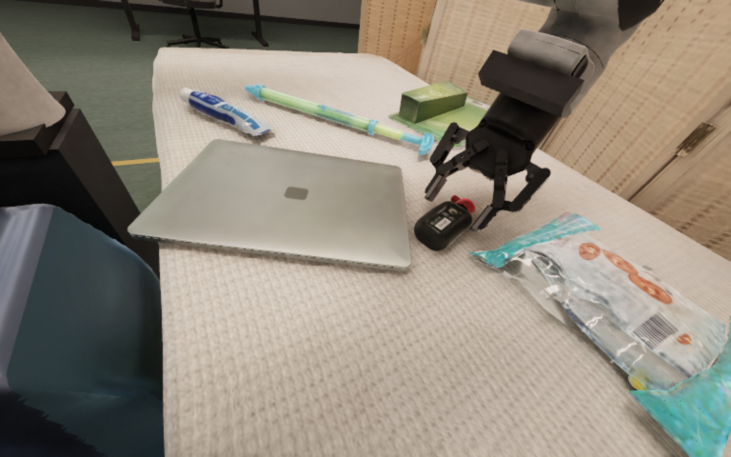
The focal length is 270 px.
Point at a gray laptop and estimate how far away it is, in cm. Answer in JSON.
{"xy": [274, 212], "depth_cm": 32.6}
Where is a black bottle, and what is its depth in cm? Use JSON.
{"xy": [449, 214], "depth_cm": 35.3}
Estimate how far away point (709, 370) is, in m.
0.23
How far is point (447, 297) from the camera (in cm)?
29.4
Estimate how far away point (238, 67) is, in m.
0.72
